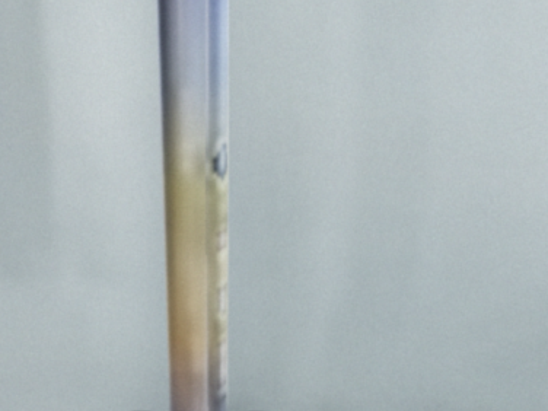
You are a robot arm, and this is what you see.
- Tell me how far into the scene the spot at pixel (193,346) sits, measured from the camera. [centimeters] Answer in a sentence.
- Its depth is about 13.4cm.
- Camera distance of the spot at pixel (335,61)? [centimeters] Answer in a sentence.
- I'd say 16.4cm.
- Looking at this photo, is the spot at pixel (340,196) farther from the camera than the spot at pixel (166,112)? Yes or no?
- yes
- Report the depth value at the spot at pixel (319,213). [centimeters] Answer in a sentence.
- It's roughly 17.2cm from the lens.
